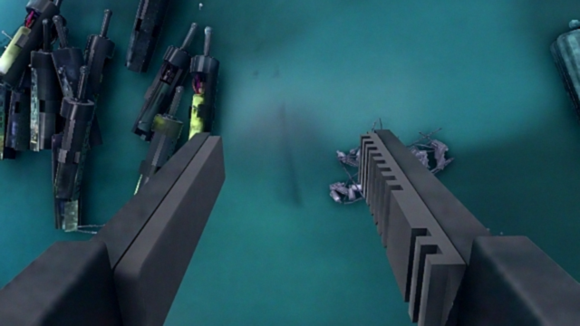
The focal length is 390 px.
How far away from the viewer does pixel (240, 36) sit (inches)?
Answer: 15.4
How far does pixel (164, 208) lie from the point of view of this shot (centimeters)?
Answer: 5.9
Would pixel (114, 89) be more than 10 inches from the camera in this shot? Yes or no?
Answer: Yes.
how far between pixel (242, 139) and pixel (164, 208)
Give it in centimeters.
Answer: 32.1
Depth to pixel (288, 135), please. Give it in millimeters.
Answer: 367
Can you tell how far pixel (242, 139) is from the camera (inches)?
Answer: 14.9
